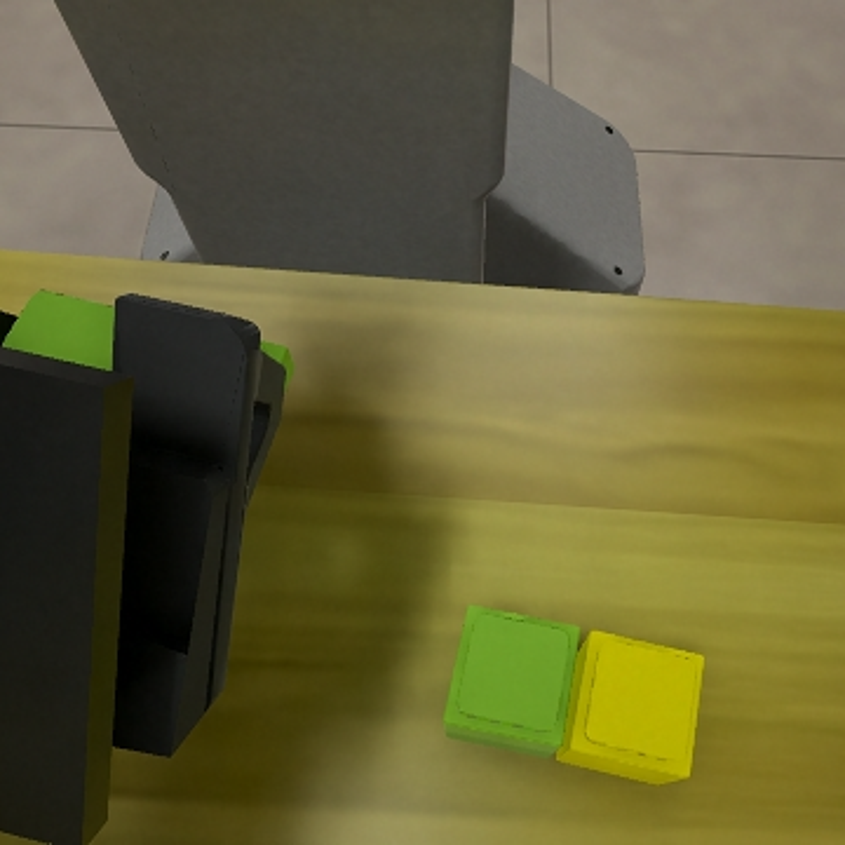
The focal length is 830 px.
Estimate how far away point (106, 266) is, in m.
0.32
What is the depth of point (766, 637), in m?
0.27
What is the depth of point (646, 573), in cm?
27.7
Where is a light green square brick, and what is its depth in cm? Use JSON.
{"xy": [524, 672], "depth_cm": 21.9}
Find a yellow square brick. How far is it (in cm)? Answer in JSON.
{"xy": [604, 724], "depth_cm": 21.4}
